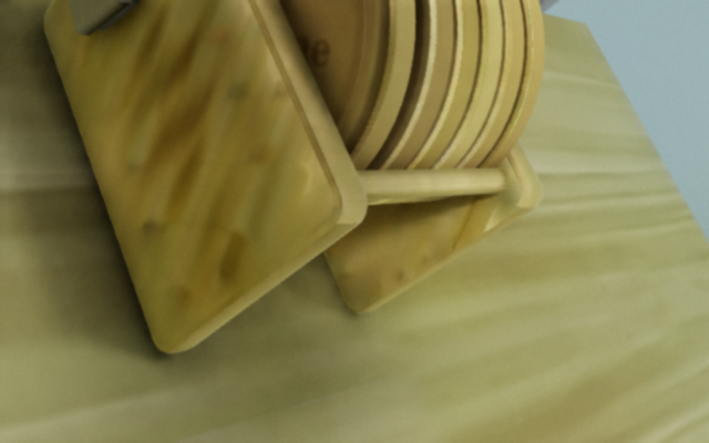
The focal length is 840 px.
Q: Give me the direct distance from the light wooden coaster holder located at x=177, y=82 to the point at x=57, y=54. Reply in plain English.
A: Around 53 millimeters, point to point.
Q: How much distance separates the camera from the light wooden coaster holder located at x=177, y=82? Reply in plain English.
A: It's roughly 188 millimeters from the lens.
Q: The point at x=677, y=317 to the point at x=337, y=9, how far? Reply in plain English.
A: Approximately 292 millimeters.
